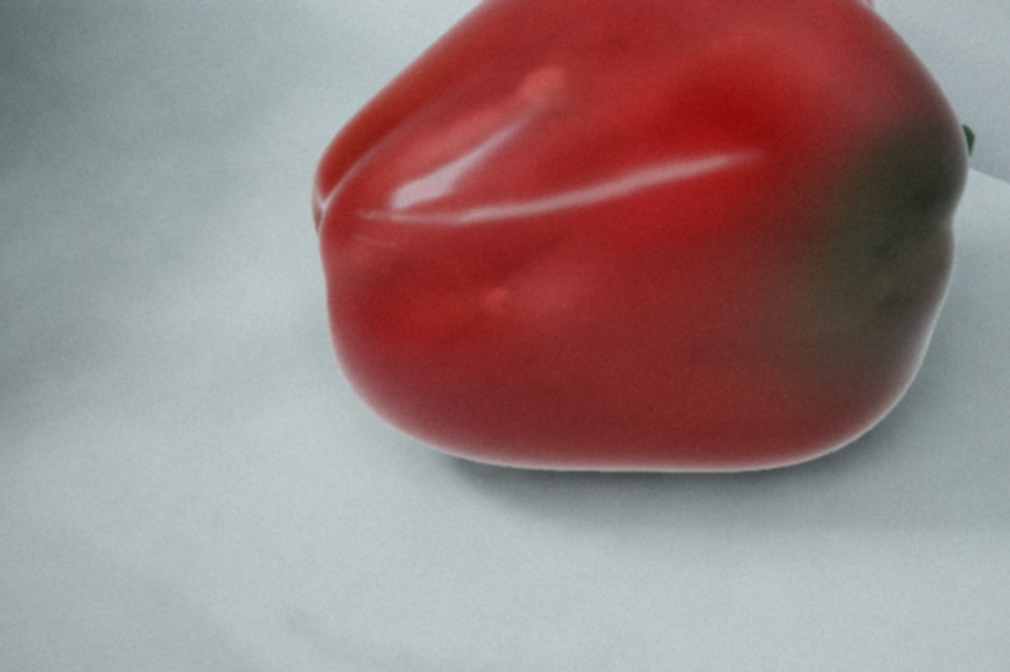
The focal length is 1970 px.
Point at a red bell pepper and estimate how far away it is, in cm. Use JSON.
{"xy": [806, 278], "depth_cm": 25.7}
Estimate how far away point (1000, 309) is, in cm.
32.6
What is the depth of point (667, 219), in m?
0.255
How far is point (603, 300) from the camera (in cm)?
26.0
